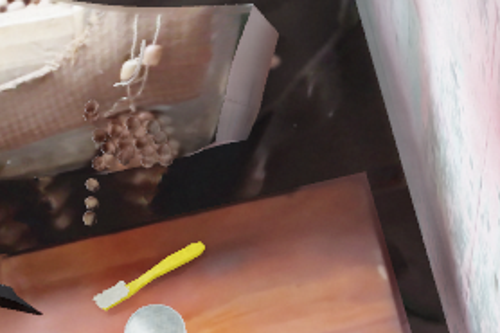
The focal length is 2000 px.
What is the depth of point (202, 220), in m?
1.967
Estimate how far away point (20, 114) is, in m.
1.872
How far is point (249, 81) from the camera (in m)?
2.081
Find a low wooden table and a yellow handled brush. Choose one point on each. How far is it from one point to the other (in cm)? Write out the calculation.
Low wooden table: at (267, 274), depth: about 193.4 cm
Yellow handled brush: at (121, 290), depth: about 192.9 cm
Difference across the image: about 14.2 cm
Depth difference = 193.4 - 192.9 = 0.5 cm
Distance = sqrt(difference across the image^2 + depth difference^2) = sqrt(14.2^2 + 0.5^2) = 14.2 cm
